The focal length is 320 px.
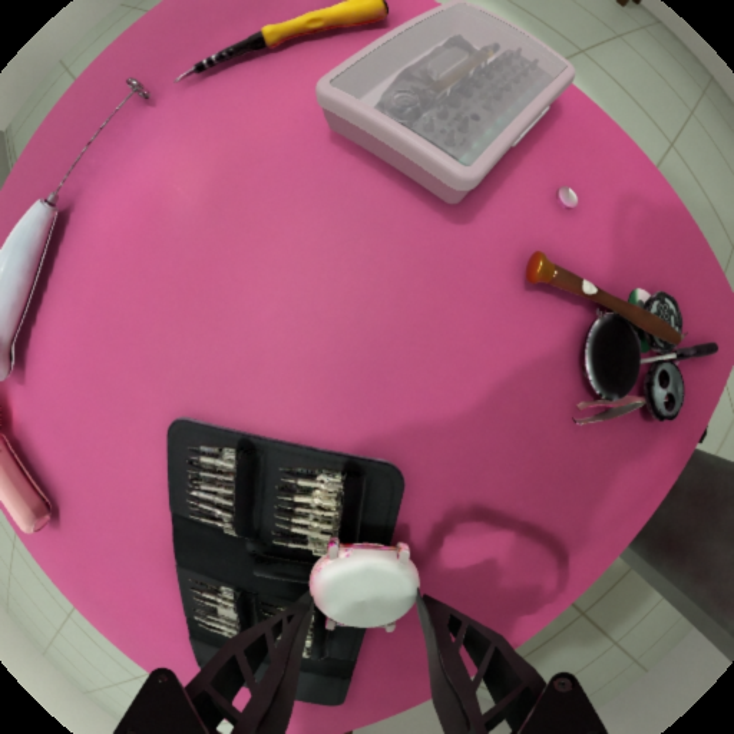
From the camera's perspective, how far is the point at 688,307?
12.0 centimetres

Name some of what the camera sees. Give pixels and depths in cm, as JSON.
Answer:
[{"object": "tweezers", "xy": [635, 400], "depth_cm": 11.8}, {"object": "black round watch glass", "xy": [607, 331], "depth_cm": 11.6}, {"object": "white handheld frother", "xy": [22, 244], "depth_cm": 9.9}, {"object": "white watch case", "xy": [366, 572], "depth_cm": 9.7}, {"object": "pink handheld fan", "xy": [30, 498], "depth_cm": 11.7}, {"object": "yellow screwdriver", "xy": [341, 15], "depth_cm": 10.0}]

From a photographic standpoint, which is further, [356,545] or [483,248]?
[483,248]

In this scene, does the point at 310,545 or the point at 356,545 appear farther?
the point at 310,545

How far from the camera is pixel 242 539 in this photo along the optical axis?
130mm

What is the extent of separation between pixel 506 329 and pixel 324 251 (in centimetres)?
8.0

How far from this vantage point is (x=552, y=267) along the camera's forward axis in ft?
0.360

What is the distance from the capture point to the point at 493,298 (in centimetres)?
12.3

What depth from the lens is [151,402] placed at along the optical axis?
0.422ft

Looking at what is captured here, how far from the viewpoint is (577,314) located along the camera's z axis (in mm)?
123

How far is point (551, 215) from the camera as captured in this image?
120 millimetres

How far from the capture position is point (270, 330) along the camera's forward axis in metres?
0.126

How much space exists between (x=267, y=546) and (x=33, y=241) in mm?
215

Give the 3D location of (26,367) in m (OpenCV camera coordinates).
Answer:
(-0.227, 0.000, 0.130)

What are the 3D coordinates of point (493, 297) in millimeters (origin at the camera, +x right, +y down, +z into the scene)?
(52, -28, 123)

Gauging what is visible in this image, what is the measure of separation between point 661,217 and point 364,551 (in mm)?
228

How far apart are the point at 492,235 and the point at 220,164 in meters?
0.128
